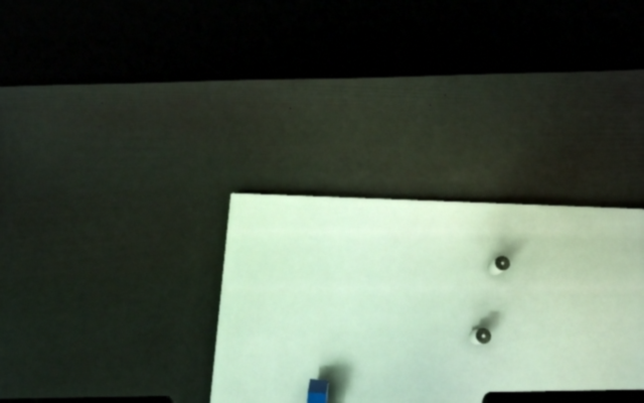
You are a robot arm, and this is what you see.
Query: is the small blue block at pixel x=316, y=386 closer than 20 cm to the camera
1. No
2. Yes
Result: 1
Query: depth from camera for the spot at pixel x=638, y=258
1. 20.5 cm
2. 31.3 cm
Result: 2
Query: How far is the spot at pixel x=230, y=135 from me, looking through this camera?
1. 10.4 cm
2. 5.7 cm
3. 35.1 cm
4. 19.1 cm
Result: 3
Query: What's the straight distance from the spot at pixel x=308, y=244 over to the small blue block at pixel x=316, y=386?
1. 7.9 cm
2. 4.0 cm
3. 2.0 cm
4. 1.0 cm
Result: 1
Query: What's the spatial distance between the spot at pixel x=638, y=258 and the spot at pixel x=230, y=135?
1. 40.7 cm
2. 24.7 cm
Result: 2
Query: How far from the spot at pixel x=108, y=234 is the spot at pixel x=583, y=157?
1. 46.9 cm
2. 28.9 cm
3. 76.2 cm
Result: 2
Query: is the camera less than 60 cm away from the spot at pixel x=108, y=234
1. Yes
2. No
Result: 1
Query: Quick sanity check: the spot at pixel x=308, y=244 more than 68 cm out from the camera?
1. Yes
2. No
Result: 2
